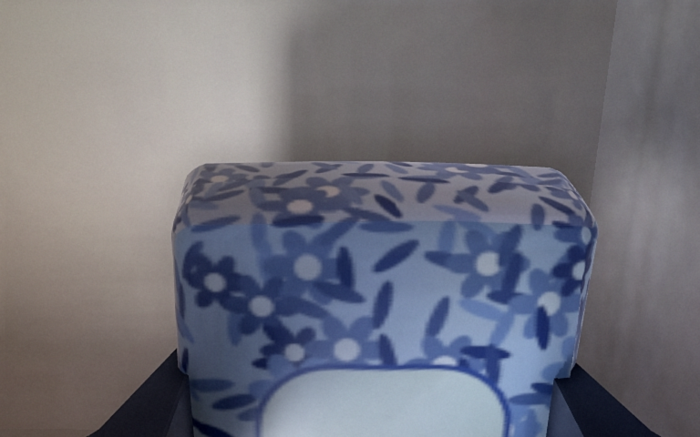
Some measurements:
Who's farther from the camera here, pixel (160, 7) or pixel (568, 316)?
It's pixel (160, 7).

Compare pixel (445, 350) with pixel (86, 218): which one is closer to the camera?
Pixel (445, 350).

Can you estimate how far pixel (86, 218) is from pixel (160, 7)?
About 1.5 in, straight-line.

Tell me the distance from the viewpoint to pixel (292, 250).
About 3.5 in from the camera.

Tell me how far into the scene pixel (251, 304) sits, measured from the camera.
3.6 in from the camera.

Give me the depth of pixel (239, 296).
I'd estimate 3.6 in.

Quick check: how far is pixel (239, 296) from pixel (568, 316)?
~1.4 in

How distant is pixel (251, 304) from pixel (292, 250)?
Estimated: 0.3 in.

